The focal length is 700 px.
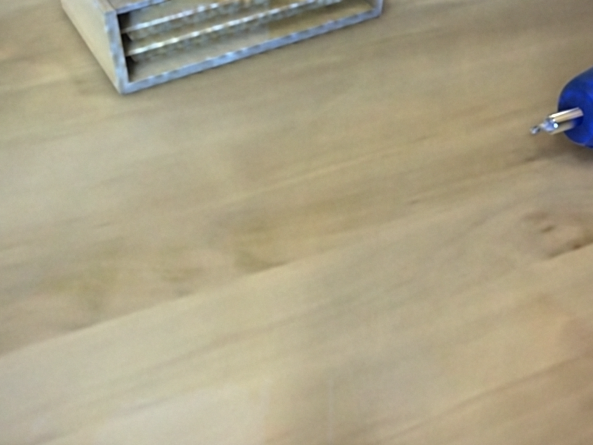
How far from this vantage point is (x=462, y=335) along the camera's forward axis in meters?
0.30

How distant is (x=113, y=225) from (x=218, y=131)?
0.09 metres

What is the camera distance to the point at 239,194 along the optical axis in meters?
0.36

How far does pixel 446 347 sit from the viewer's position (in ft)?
0.98

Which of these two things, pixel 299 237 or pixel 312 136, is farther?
pixel 312 136

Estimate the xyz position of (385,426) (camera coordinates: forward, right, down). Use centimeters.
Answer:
(27.4, 3.4, 7.9)

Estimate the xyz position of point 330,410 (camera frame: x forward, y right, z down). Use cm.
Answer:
(27.8, 1.3, 7.4)

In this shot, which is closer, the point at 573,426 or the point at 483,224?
the point at 573,426

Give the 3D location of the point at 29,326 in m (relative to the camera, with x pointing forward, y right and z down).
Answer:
(0.300, -0.115, 0.045)

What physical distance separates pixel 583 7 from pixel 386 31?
0.459ft

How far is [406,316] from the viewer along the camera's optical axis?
0.31 metres

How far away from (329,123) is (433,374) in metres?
0.16

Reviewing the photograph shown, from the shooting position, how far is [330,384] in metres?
0.29

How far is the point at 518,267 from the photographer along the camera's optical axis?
0.33 m

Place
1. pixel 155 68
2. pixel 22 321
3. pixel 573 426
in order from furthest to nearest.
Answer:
1. pixel 155 68
2. pixel 22 321
3. pixel 573 426

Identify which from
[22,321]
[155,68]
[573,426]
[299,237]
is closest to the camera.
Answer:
[573,426]

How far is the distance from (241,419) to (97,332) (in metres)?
0.07

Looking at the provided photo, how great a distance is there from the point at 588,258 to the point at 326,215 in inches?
4.91

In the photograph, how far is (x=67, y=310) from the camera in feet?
1.00

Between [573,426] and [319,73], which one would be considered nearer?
[573,426]

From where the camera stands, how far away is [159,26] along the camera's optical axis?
404 mm

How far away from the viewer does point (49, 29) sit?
45.4 centimetres

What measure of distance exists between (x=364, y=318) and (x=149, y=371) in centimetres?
9.5
